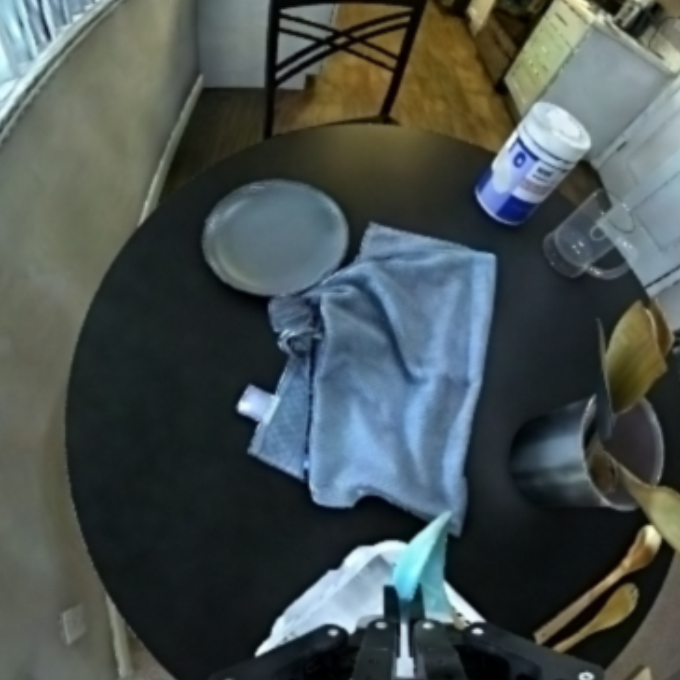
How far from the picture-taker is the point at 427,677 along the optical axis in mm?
84

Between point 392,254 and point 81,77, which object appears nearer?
point 392,254

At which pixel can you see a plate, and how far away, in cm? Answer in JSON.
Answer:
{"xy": [256, 220], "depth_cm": 54.7}

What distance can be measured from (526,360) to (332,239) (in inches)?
13.06

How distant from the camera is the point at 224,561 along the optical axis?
38.2cm

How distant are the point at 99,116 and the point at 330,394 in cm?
103.1

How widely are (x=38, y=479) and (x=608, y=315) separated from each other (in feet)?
3.98

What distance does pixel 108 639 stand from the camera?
2.527ft

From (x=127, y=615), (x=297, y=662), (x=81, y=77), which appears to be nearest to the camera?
(x=297, y=662)

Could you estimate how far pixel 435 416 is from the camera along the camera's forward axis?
0.46 meters

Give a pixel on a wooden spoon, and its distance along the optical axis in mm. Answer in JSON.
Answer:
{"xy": [645, 554], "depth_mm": 433}

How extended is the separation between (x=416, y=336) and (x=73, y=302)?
885mm

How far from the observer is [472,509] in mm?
441

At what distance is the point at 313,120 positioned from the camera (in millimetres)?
1732

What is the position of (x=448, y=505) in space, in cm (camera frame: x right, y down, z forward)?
(12.5, 19.4, 41.9)

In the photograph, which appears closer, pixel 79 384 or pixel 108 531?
pixel 108 531

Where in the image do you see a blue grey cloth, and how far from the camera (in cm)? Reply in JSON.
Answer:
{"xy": [425, 330], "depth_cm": 50.6}

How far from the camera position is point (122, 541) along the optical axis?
370mm

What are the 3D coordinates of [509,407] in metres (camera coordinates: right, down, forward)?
(0.233, 0.090, 0.501)

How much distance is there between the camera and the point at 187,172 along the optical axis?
1.51 m
